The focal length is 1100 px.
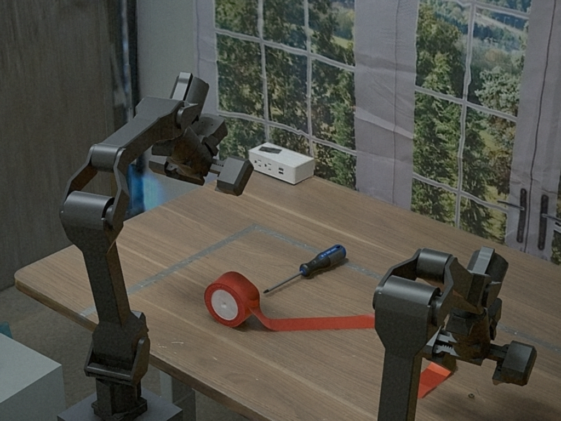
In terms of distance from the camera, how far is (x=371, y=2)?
2.223 meters

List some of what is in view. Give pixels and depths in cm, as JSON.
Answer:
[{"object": "white power socket box", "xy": [279, 167], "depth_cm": 249.0}, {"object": "red ribbon", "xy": [241, 301], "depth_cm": 192.5}]

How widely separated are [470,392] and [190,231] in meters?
0.738

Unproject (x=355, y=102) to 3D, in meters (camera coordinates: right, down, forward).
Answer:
(0.161, -0.231, 2.366)

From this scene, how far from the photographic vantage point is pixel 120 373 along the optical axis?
1681mm

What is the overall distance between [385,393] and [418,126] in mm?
1004

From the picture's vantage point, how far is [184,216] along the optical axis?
2346 mm

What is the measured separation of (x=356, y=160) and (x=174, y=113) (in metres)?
0.818

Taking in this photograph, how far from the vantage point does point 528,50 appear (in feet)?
6.678

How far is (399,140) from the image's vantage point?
2323mm

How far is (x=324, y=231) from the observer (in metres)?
2.293

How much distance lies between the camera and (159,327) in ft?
6.449

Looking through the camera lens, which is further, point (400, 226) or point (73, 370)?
point (73, 370)

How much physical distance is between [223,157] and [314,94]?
1.137 ft

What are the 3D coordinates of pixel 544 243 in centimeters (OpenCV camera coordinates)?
(52.0, 6.5, 217.9)

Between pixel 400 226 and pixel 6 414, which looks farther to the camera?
pixel 6 414

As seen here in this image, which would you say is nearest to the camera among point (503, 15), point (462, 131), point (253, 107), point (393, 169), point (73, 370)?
point (503, 15)

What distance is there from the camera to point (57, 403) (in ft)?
9.383
